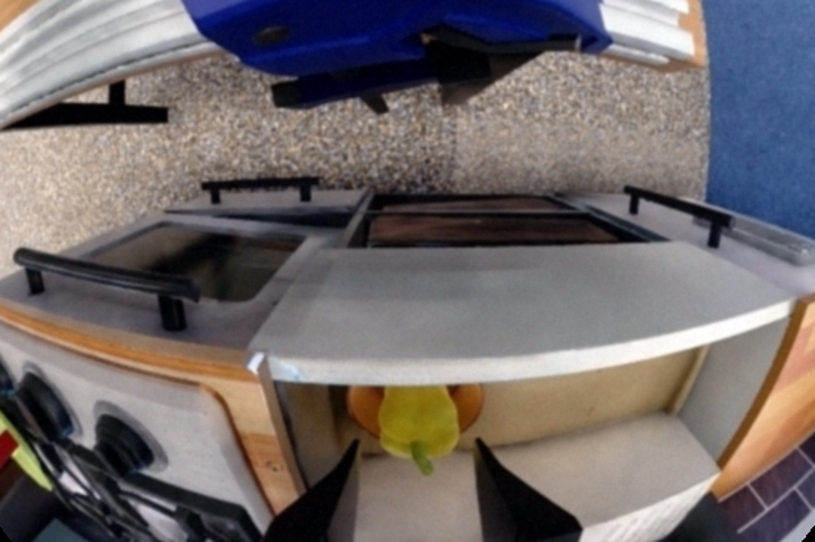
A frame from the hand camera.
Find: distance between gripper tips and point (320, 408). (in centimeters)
7.3 cm

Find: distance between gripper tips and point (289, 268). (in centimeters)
19.9 cm

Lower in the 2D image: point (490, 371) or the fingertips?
the fingertips

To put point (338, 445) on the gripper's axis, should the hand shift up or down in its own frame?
down

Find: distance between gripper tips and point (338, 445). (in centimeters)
12.3 cm

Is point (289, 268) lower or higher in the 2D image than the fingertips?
higher

